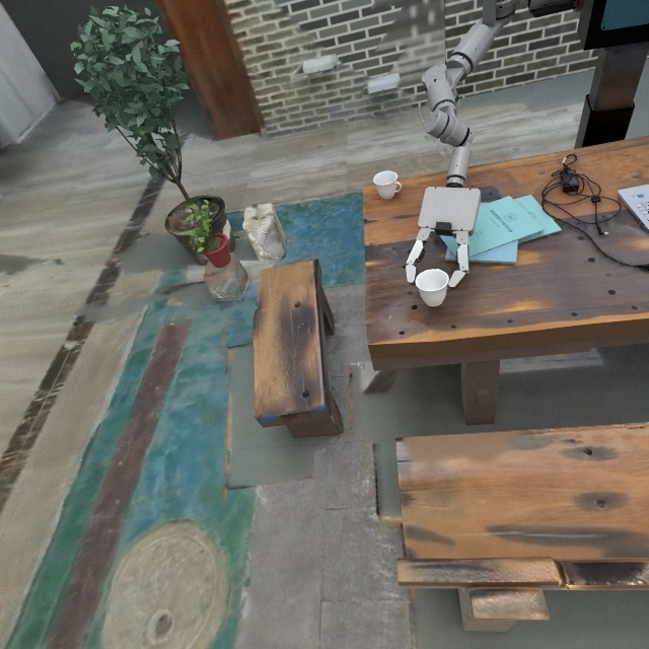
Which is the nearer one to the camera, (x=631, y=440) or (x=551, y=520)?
(x=551, y=520)

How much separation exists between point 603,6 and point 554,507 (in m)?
1.513

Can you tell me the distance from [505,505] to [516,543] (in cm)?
9.6

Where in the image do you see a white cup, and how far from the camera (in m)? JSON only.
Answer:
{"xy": [434, 296], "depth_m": 1.198}

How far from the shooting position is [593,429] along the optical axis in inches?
50.49

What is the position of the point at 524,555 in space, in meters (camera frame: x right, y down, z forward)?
(0.519, 0.597, 1.127)

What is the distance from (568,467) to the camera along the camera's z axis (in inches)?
48.56

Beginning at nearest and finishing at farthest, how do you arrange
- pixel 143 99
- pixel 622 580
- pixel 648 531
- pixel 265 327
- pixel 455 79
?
pixel 622 580 → pixel 648 531 → pixel 455 79 → pixel 265 327 → pixel 143 99

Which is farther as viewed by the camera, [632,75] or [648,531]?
[632,75]

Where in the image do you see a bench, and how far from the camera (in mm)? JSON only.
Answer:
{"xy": [527, 535], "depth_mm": 1152}

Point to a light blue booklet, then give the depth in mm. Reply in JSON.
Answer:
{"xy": [503, 253], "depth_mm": 1367}

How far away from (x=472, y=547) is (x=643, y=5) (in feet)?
5.511

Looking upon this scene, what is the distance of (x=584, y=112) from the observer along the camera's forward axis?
5.554 ft

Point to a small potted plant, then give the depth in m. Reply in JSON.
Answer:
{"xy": [215, 241], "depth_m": 2.321}

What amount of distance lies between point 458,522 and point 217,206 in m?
2.254

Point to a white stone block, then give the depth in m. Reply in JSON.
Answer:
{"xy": [268, 246], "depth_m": 2.622}

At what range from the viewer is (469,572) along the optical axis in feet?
2.689

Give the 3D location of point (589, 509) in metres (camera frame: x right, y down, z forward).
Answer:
(0.706, 0.493, 1.159)

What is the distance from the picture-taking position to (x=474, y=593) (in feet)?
2.609

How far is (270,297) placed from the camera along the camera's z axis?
194.2 cm

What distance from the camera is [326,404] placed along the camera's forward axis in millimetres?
1540

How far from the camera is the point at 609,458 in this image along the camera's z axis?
4.014 feet

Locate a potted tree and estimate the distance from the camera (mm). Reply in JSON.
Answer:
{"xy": [127, 74], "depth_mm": 1897}
